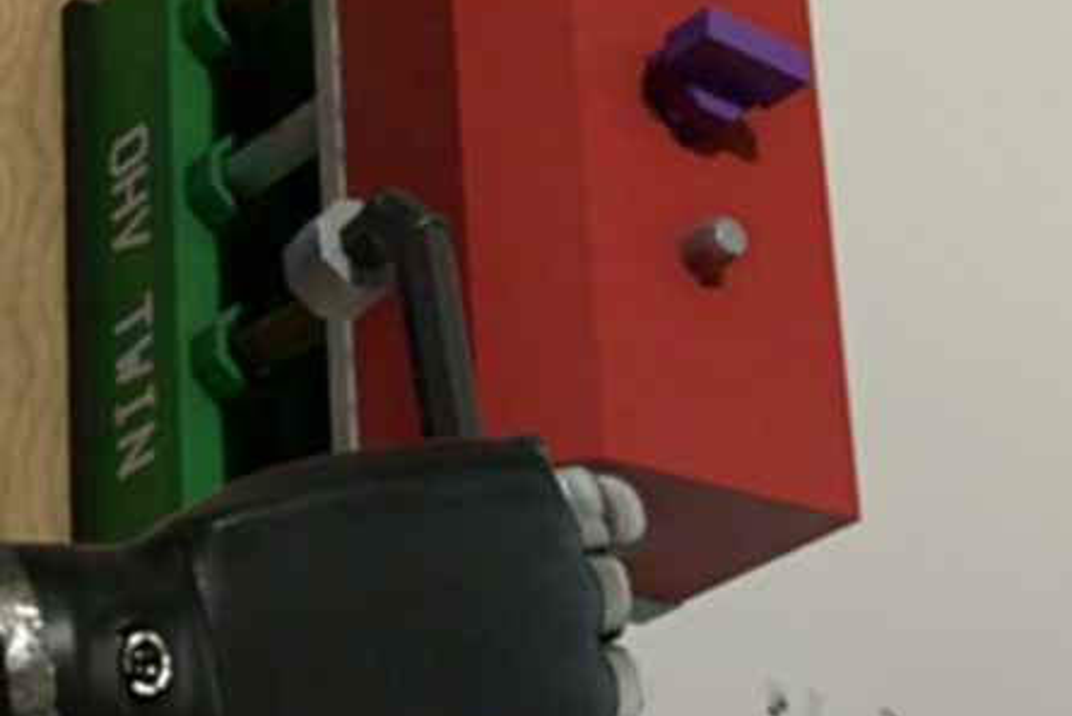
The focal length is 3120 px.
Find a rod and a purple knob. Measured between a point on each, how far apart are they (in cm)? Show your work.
Rod: at (246, 174), depth ≈ 86.3 cm
Purple knob: at (702, 68), depth ≈ 77.6 cm
Difference across the image ≈ 12.8 cm
Depth difference = 86.3 - 77.6 = 8.7 cm
Total distance = sqrt(difference across the image^2 + depth difference^2) = sqrt(12.8^2 + 8.7^2) = 15.5 cm
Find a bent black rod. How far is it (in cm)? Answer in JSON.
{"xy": [328, 249], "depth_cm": 72.5}
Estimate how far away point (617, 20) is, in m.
0.787
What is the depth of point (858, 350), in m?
1.132
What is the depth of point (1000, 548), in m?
1.154
